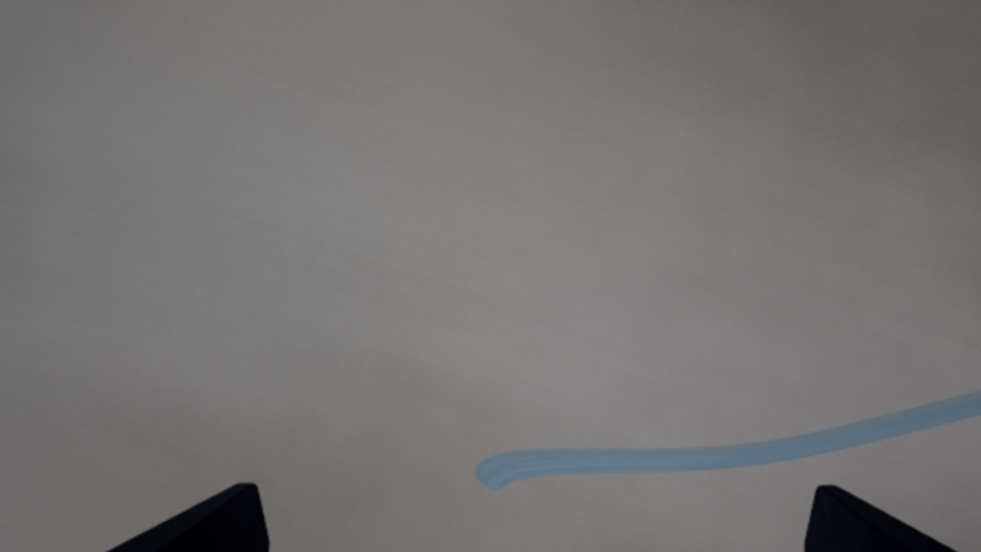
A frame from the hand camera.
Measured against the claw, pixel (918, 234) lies right.
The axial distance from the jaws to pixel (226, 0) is 160 millimetres.
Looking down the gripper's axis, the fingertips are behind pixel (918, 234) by 130 millimetres.
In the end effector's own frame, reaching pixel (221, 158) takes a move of 103 millimetres to the left, 27 millimetres up and 135 millimetres forward.
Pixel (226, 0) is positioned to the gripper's left.
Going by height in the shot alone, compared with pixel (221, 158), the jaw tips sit lower.
